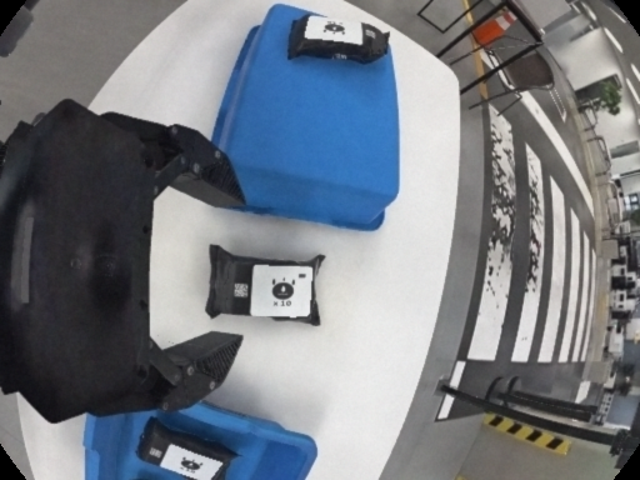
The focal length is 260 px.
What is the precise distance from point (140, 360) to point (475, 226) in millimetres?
1850

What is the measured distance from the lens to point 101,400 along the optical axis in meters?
0.04

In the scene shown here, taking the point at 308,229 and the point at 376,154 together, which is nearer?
the point at 376,154

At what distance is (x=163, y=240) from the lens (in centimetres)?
25.7

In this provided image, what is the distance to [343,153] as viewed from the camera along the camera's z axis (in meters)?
0.26

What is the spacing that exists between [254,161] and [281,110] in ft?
0.21

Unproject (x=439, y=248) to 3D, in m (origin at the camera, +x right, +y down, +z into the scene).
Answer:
(0.195, 0.013, 0.397)

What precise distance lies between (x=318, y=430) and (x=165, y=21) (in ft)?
2.20

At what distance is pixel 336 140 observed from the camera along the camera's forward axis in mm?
255

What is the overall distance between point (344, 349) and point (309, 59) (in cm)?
36.4

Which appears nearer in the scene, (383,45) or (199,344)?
(199,344)

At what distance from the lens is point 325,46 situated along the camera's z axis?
0.24 m

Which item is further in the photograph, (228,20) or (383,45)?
(228,20)

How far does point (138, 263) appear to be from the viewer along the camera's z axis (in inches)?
2.60

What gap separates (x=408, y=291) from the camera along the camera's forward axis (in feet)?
1.20

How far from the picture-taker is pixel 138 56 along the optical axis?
25.3 cm

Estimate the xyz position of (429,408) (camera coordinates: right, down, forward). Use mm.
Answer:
(670, 1030, 1273)
